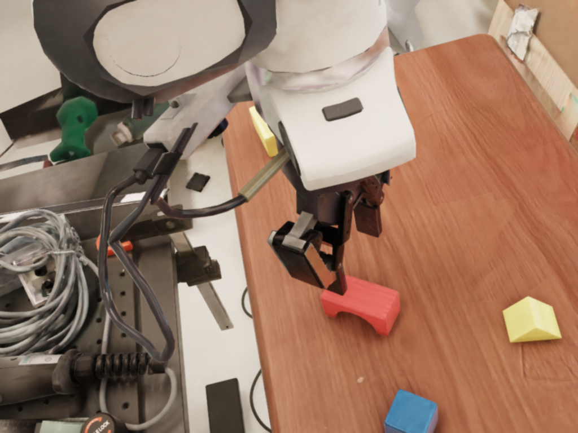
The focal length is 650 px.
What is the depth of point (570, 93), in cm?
67.2
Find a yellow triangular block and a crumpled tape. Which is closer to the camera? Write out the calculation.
Yellow triangular block: pixel (519, 323), depth ≈ 52.1 cm
Crumpled tape: pixel (516, 29), depth ≈ 74.7 cm
Depths: 52.1 < 74.7
Closer: yellow triangular block
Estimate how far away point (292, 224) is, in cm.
44.4
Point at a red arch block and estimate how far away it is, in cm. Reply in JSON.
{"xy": [377, 313], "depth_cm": 52.9}
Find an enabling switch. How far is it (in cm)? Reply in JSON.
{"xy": [50, 367], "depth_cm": 59.2}
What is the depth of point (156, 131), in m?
0.417
